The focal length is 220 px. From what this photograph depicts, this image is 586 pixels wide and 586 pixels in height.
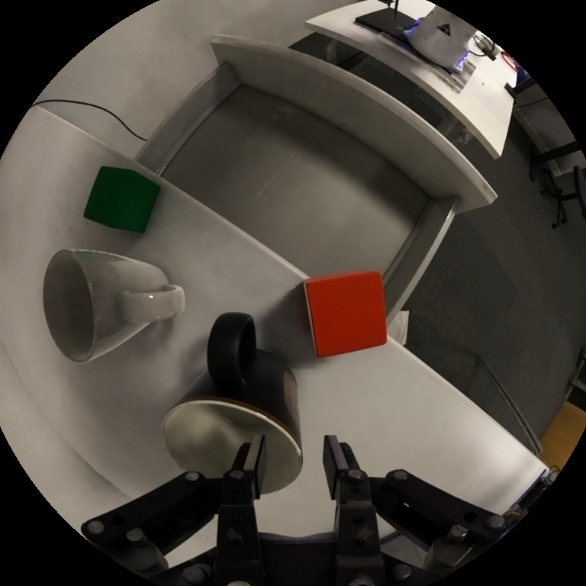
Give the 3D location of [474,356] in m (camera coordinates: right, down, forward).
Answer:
(1.261, 0.442, 1.130)

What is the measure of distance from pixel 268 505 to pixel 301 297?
312 mm

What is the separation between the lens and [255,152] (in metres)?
0.35

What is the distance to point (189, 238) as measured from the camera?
0.585 feet

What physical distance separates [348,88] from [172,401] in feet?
1.59

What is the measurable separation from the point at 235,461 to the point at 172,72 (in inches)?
51.10

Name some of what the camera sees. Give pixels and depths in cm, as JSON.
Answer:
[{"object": "green cube", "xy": [120, 191], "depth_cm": 12.5}, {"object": "white mug", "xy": [92, 298], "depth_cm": 8.1}, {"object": "red cube", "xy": [357, 313], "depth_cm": 13.5}, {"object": "long thin grey strip", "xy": [496, 381], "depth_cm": 87.9}]

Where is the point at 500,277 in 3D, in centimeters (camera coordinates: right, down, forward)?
(144.8, -10.9, 106.9)

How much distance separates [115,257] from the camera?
4.45 inches

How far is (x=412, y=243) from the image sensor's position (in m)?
0.36

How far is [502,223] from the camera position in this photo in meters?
1.03

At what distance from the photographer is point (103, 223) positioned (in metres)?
0.13

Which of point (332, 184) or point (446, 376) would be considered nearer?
point (332, 184)

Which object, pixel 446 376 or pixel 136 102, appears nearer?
pixel 136 102

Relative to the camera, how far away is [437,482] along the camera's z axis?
0.22 meters

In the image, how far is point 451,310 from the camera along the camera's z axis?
109.3cm

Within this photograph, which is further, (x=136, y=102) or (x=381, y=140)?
(x=136, y=102)

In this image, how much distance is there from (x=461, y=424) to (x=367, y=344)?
0.24 meters
